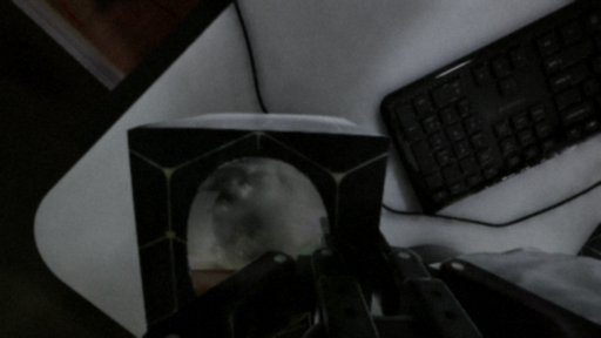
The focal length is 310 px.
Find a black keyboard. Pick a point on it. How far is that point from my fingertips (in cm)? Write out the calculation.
Where the fingertips would meet: at (344, 234), depth ~ 16.7 cm
Black keyboard: at (527, 76), depth ~ 30.8 cm
Forward = object depth - fingertip depth = 30.8 - 16.7 = 14.1 cm
Right of the fingertips ~ 20.2 cm
Down from the fingertips ~ -12.7 cm
Straight-line distance = sqrt(forward**2 + right**2 + down**2) = sqrt(14.1**2 + 20.2**2 + (-12.7)**2) = 27.7 cm
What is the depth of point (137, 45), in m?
0.974
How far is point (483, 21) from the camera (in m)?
0.308
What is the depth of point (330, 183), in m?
0.136
